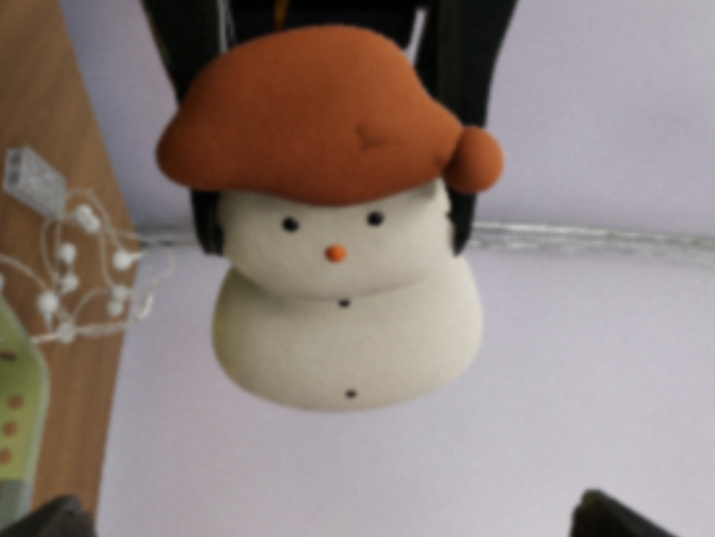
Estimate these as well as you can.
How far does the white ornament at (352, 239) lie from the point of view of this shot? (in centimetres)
12.4 cm.
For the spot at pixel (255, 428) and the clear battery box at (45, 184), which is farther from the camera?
The spot at pixel (255, 428).
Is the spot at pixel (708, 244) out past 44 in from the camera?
No.
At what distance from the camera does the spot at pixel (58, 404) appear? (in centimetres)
48.8 cm.
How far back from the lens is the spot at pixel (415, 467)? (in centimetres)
63.6 cm.
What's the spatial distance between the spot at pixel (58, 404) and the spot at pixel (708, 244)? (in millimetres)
855 mm.
